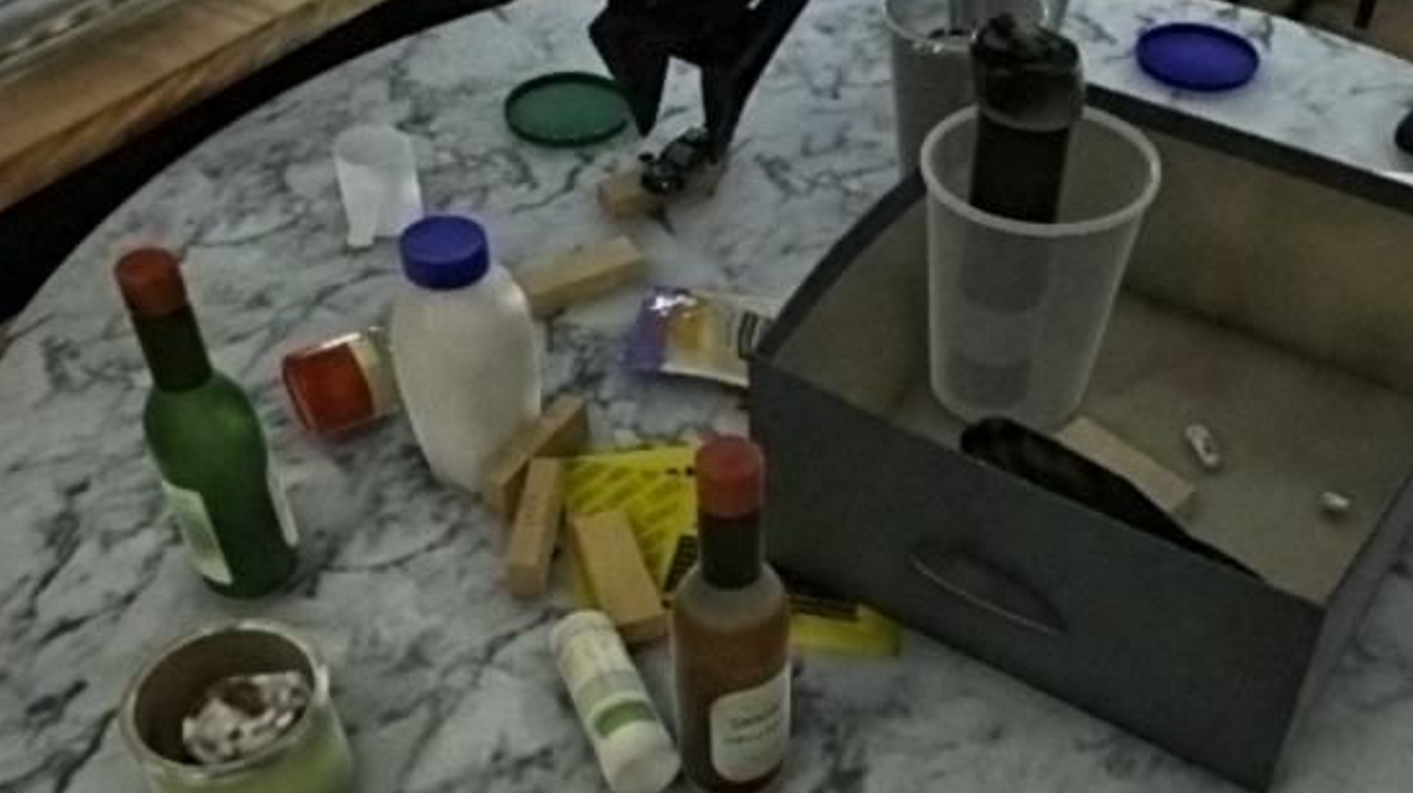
Width across the small white tube near (x=637, y=765), please. I need it in centimeters. Number only.
3.0
I'm curious how long the small white tube near (x=637, y=765) is. I need it in centimeters. Number only.
8.2
dist the small jar near (x=366, y=366) to the small white tube near (x=637, y=765) in centimeters? Number only.
28.6
